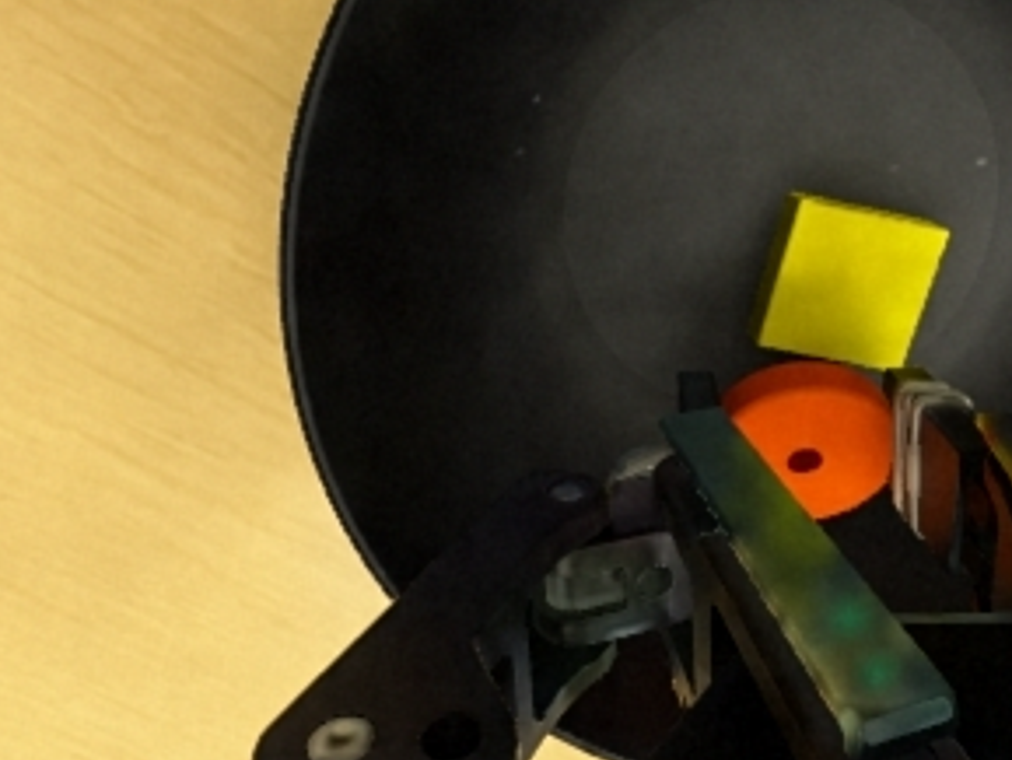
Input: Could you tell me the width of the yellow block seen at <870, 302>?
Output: 33 mm
